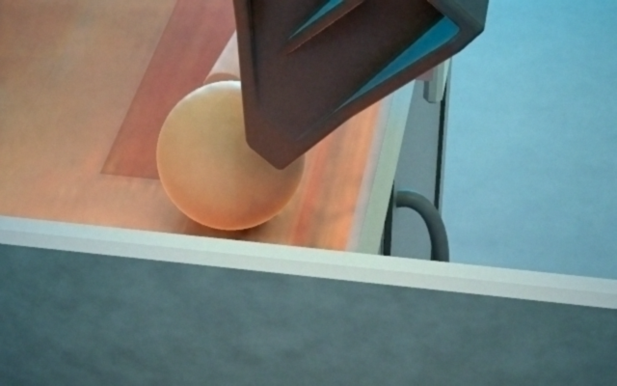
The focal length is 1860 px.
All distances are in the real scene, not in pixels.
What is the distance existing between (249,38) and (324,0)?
2.2 centimetres

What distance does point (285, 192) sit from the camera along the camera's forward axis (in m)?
0.506

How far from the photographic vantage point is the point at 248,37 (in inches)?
17.73

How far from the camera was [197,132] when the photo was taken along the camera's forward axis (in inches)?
19.58

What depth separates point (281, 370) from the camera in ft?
0.729

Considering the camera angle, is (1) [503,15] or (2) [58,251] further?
(1) [503,15]

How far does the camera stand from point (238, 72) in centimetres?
56.1

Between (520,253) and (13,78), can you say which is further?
(520,253)

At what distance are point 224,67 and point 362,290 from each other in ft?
1.177

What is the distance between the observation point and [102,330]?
0.728 feet

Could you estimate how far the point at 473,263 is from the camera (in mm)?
1403

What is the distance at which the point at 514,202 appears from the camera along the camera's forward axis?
146.9 cm

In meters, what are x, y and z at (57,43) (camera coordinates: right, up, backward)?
(-0.081, 0.048, -0.604)

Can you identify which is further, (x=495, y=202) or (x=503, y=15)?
(x=503, y=15)

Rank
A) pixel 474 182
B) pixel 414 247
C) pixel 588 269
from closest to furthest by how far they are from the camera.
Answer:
pixel 414 247 → pixel 588 269 → pixel 474 182

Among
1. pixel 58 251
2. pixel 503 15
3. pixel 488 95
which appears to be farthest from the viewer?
pixel 503 15

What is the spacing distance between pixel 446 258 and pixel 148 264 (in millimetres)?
635

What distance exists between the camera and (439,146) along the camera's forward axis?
1150mm

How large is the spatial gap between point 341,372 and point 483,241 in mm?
1212

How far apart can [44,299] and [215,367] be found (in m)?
0.022

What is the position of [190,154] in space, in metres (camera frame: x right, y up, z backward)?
(-0.032, 0.010, -0.497)

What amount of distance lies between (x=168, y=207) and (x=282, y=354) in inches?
12.32

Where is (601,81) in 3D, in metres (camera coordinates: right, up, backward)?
(0.254, 0.097, -1.619)
